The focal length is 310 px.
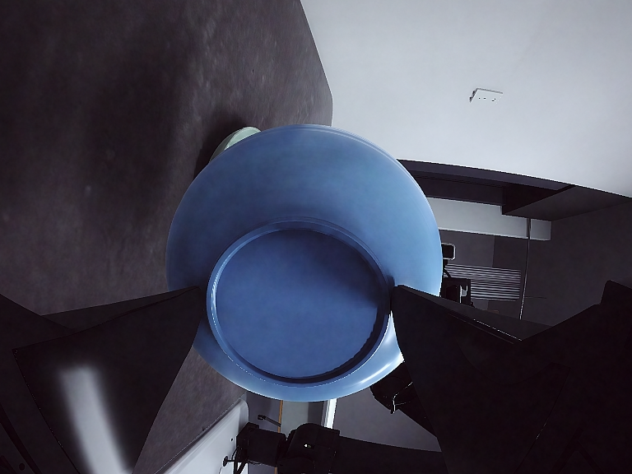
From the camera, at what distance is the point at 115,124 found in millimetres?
177

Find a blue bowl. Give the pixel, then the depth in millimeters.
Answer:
(270, 243), 94 millimeters

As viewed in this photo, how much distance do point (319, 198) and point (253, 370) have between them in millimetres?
65

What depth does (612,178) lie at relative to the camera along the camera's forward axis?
1054 millimetres

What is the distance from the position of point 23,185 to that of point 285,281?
157 millimetres

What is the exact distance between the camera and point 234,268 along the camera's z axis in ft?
0.313

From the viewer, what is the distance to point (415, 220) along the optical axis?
10.3 centimetres

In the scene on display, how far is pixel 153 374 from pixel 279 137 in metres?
0.088

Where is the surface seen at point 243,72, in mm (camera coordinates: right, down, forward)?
(-93, -212, 353)

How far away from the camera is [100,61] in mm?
148

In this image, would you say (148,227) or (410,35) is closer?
(148,227)

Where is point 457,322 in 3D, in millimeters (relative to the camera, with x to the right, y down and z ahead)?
(30, 18, 58)

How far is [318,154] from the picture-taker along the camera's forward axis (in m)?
0.100

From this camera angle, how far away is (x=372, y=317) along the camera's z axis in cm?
9.9

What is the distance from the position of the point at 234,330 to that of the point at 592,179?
186.1 cm

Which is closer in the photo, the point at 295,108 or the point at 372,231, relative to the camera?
the point at 372,231

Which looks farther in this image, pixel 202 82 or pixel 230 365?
pixel 202 82

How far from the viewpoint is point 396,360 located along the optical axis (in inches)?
4.37
